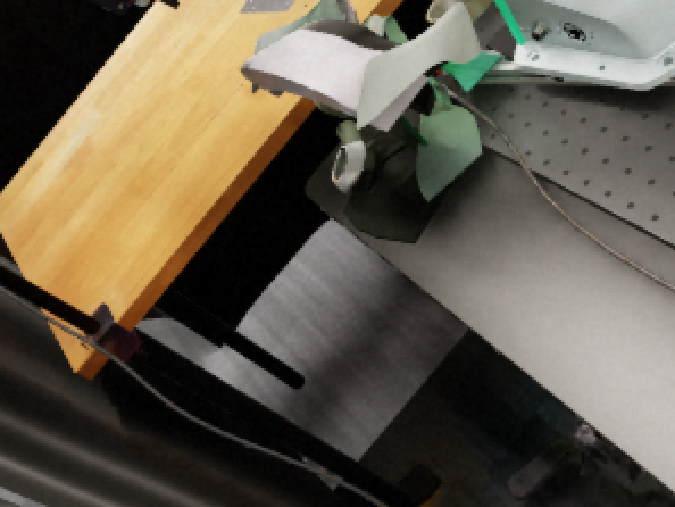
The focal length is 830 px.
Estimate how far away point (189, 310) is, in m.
1.78
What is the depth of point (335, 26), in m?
0.76
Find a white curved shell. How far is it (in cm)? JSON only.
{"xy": [392, 85], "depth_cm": 70.1}
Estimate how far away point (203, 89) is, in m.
1.26
